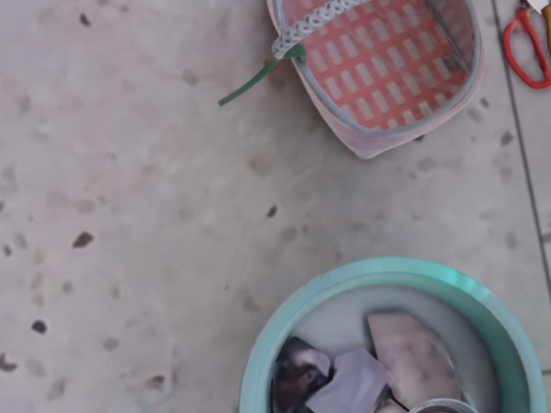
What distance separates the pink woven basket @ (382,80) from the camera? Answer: 2.10 metres
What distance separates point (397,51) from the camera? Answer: 2.10 metres
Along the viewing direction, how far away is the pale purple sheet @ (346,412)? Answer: 1.90 metres
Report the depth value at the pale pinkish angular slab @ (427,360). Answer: 1.92 metres
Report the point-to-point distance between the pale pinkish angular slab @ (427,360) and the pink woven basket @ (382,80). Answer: 0.38 metres
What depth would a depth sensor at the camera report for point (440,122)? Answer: 1.99 metres
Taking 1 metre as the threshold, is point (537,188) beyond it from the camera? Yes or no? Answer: Yes
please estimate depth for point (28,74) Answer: 2.12 metres
